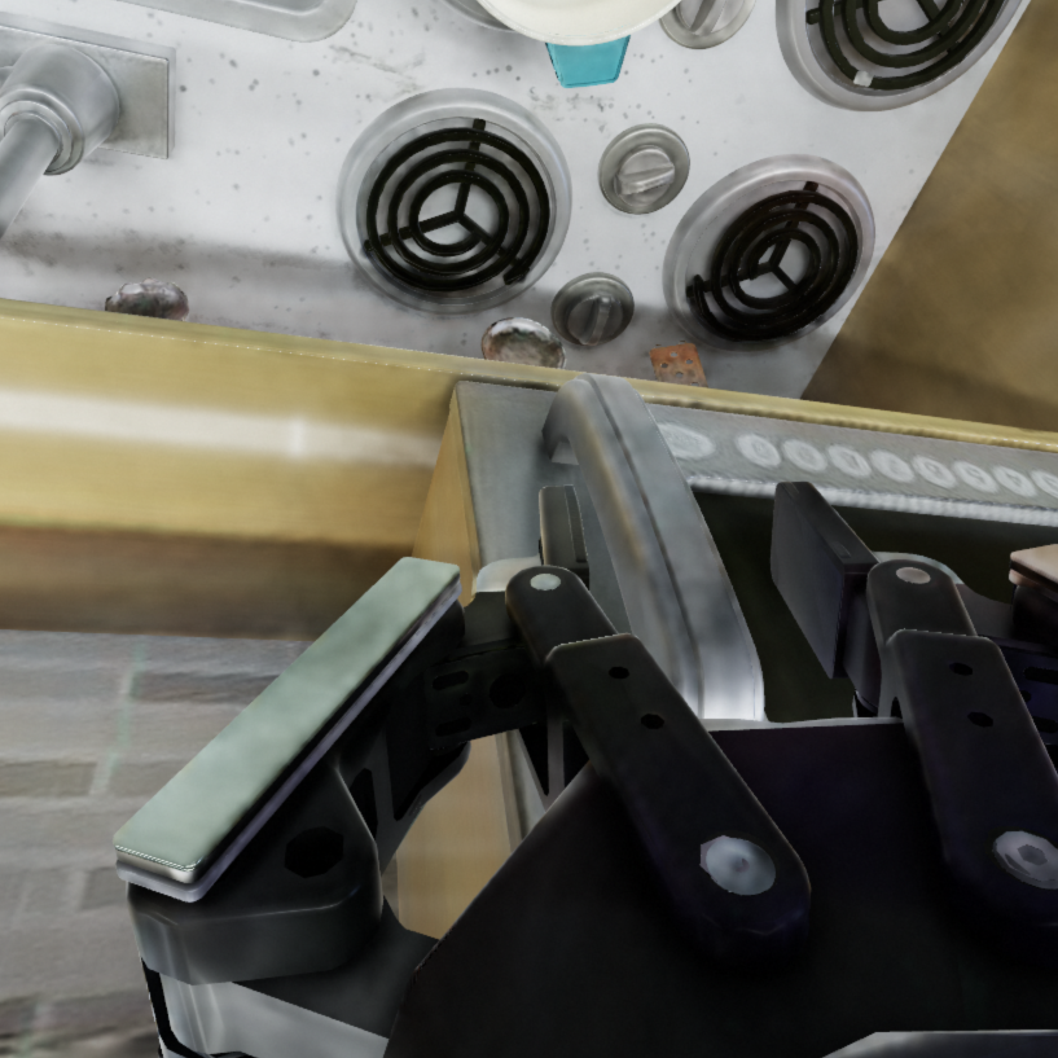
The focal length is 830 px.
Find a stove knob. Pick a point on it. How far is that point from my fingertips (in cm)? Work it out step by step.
Where the fingertips would meet: pixel (671, 521), depth ≈ 17.2 cm
Stove knob: pixel (631, 175), depth ≈ 46.9 cm
Ahead = object depth - fingertip depth = 46.9 - 17.2 = 29.7 cm
Right of the fingertips ≈ 3.9 cm
Down from the fingertips ≈ -15.9 cm
Distance = √(ahead² + right² + down²) = √(29.7² + 3.9² + (-15.9)²) = 33.9 cm
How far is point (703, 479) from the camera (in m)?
0.246
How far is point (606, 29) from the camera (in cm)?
36.2
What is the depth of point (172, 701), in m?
0.292
